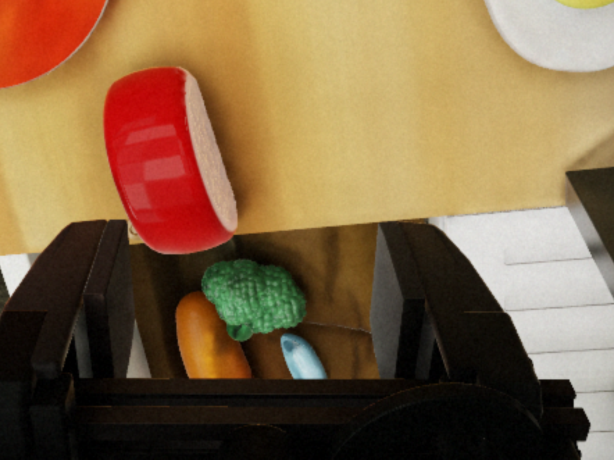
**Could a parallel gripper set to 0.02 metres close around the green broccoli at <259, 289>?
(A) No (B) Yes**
A

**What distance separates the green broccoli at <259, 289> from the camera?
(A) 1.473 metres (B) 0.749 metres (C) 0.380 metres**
C

